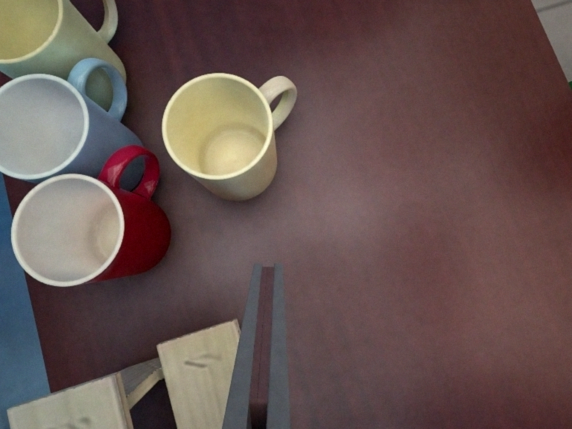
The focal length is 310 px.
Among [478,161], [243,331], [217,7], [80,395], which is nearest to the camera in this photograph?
[243,331]

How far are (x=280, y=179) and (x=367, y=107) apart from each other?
121mm

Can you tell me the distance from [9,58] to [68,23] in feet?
0.276

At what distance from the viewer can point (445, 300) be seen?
1.004ft

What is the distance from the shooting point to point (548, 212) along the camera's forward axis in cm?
31.6

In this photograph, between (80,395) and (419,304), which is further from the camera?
(419,304)

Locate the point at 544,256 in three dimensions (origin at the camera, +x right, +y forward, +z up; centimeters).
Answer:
(25.9, 31.1, -4.2)

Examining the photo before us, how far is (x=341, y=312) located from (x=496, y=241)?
0.172m

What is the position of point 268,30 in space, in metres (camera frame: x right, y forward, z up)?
(-0.019, 0.339, 0.202)

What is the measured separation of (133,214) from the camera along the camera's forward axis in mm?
237

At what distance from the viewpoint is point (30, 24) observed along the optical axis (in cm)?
28.6

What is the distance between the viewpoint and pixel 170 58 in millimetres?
336

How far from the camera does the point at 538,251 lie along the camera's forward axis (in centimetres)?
31.1

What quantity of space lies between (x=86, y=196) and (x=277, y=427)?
26.5cm

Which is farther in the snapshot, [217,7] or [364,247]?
[217,7]

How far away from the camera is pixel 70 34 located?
24.6 centimetres

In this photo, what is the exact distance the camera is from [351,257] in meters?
0.311
